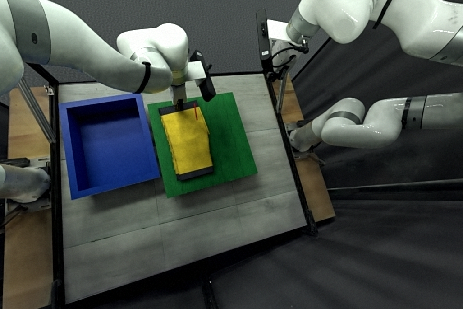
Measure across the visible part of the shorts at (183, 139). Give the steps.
Physical size ≈ 15.9 cm
Edge pixels: (169, 144), (209, 133)
Size in pixels = √((209 − 169)² + (144 − 133)²) = 41 px
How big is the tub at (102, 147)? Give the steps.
Physical size ≈ 34.4 cm
Edge pixels: (102, 97), (115, 188)
Size in pixels = √((115 − 102)² + (188 − 97)²) = 92 px
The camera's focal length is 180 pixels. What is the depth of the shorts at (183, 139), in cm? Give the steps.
Distance = focal length × physical size ÷ size in pixels = 180 × 15.9 ÷ 41 = 69.8 cm
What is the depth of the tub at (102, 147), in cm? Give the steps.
Distance = focal length × physical size ÷ size in pixels = 180 × 34.4 ÷ 92 = 67.3 cm
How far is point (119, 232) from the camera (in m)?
0.635
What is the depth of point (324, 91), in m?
1.265
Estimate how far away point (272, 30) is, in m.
0.479
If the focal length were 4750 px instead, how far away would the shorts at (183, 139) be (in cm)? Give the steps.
Distance = focal length × physical size ÷ size in pixels = 4750 × 15.9 ÷ 41 = 1842.1 cm
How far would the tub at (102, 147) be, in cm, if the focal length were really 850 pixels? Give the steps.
Distance = focal length × physical size ÷ size in pixels = 850 × 34.4 ÷ 92 = 317.8 cm
